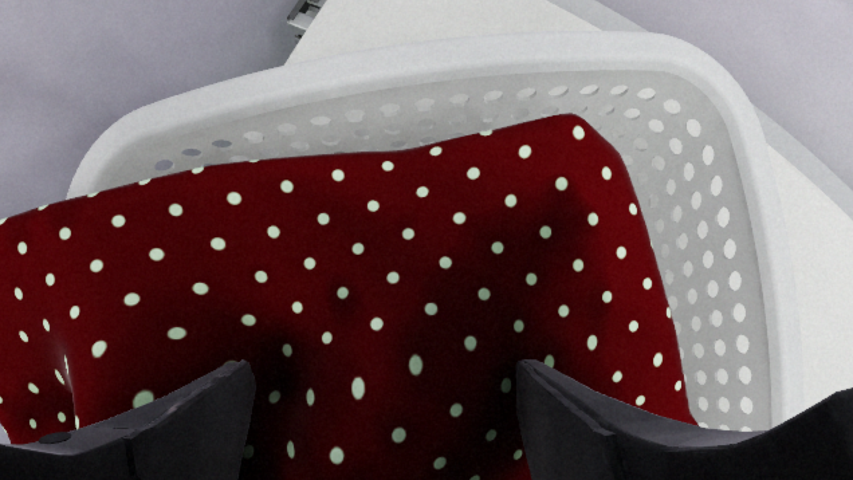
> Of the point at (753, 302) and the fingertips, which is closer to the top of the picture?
the point at (753, 302)
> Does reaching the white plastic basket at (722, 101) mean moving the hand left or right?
right
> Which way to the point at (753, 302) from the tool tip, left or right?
right
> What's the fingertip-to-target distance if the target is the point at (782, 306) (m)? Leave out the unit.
0.147
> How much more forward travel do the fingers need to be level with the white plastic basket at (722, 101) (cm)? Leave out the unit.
7.2
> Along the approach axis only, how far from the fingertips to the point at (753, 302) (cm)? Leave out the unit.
2.3
